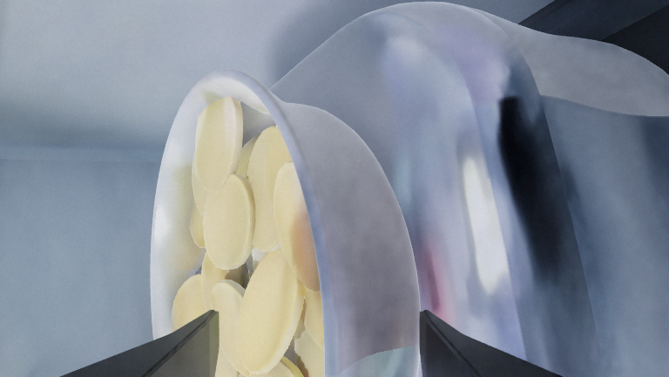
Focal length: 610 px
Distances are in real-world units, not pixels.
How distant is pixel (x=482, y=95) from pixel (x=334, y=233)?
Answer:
~77 millimeters
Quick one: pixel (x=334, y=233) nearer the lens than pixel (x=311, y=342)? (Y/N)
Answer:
Y
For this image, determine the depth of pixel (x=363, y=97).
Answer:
~261 millimeters
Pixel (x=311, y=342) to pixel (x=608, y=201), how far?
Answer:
~123 millimeters
